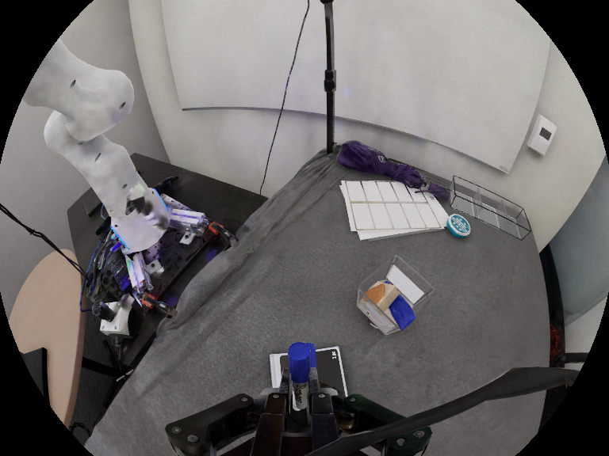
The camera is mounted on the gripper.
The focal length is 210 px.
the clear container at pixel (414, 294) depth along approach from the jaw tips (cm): 19.6
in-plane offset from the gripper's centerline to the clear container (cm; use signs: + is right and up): +20.4, +2.3
